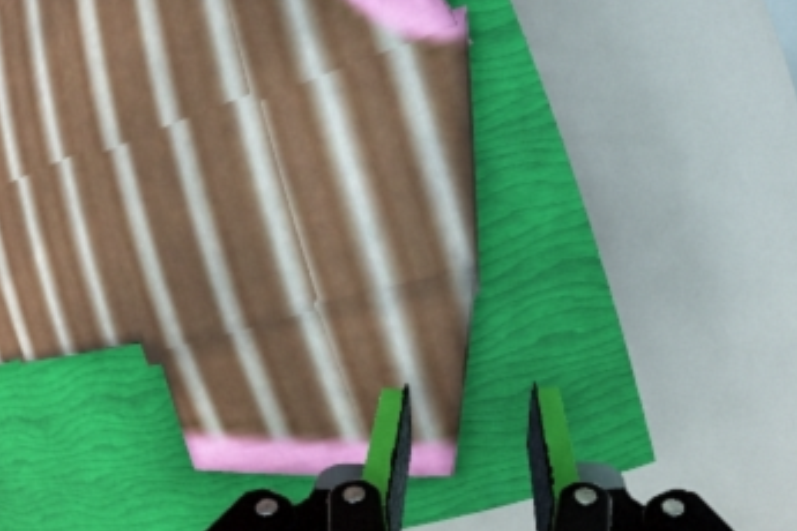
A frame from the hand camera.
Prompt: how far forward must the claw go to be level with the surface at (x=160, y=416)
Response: 3.1 centimetres

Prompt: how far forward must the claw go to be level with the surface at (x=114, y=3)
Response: 5.7 centimetres

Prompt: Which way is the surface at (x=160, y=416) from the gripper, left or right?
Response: Left

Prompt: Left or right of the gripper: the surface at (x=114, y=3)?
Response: Left

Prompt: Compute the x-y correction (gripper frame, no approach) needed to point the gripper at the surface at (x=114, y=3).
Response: 12.9 centimetres left and 12.3 centimetres up

